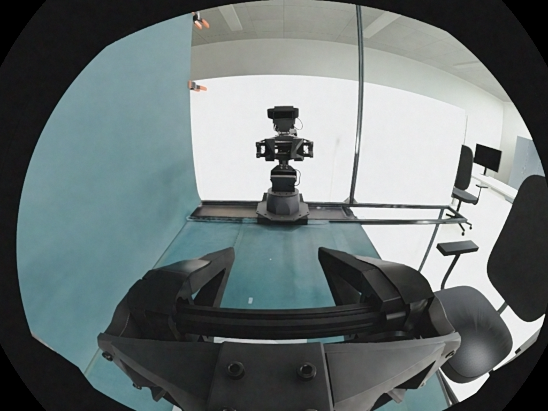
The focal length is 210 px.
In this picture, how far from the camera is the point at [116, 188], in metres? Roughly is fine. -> It's roughly 0.42 m from the lens.
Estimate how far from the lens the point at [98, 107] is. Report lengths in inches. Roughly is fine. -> The camera is 12 in from the point at [98, 107].
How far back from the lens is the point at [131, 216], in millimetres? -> The camera is 483 mm from the point at [131, 216].
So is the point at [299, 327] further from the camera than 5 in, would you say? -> Nope
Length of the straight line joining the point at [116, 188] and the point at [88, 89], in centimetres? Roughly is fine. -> About 25 cm apart.
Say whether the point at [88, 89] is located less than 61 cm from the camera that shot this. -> Yep
